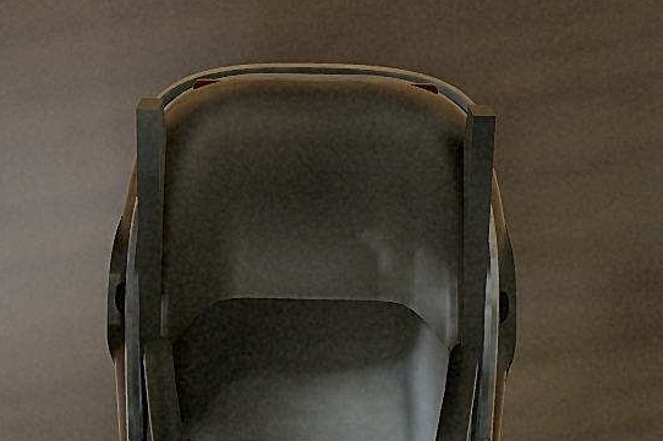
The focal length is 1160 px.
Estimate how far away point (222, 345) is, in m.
0.08
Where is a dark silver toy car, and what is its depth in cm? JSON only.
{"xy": [261, 365], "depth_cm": 7.6}
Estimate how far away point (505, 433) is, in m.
0.14
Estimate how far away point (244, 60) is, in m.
0.14
